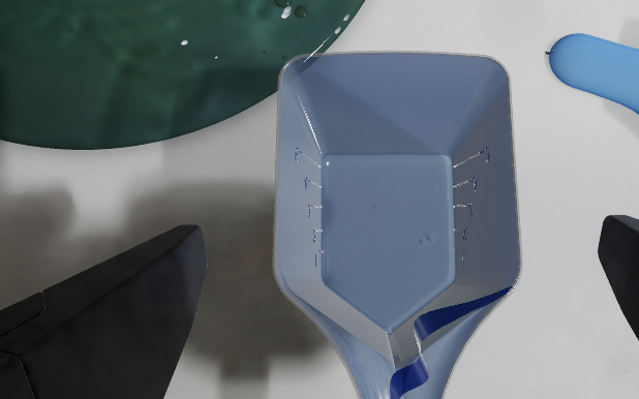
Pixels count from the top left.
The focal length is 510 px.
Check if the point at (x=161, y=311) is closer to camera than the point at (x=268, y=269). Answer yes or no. Yes.
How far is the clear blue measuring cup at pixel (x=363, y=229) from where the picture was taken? 7.9 in.
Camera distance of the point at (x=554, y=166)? 7.8 in.
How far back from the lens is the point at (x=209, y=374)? 7.8 in.
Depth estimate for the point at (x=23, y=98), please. 8.4 in.
